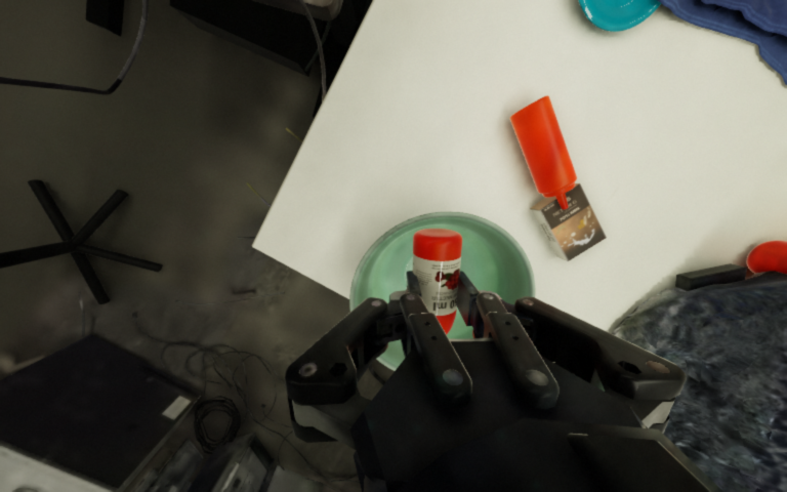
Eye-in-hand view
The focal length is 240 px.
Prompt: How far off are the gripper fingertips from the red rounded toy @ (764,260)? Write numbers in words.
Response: Four hundred twenty-eight millimetres.

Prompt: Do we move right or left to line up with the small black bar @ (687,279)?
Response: Right.

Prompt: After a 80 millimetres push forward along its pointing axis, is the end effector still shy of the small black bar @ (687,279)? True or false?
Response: True.

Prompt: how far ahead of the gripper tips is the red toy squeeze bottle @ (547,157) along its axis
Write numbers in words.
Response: Eighty-six millimetres.

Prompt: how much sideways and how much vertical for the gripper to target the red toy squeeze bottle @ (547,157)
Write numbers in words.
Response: Right: one hundred twenty-one millimetres; up: ninety-three millimetres.

